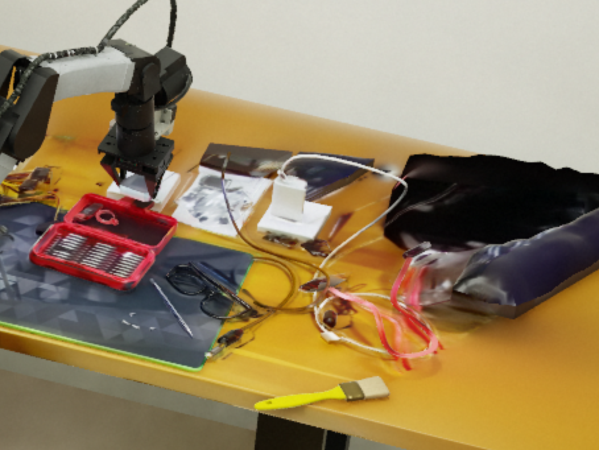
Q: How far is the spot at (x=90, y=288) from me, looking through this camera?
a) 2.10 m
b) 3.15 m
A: b)
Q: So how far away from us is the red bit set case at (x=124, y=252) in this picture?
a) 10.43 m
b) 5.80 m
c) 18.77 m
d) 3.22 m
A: d)
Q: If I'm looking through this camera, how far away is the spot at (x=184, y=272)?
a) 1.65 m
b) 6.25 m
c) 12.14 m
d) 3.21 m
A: d)
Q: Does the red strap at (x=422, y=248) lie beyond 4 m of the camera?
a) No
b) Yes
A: a)
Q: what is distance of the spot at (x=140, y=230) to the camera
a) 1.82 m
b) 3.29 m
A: b)
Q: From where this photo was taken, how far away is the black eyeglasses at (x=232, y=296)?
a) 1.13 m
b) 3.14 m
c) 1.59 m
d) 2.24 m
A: b)
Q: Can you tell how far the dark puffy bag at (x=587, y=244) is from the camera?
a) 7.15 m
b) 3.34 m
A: b)
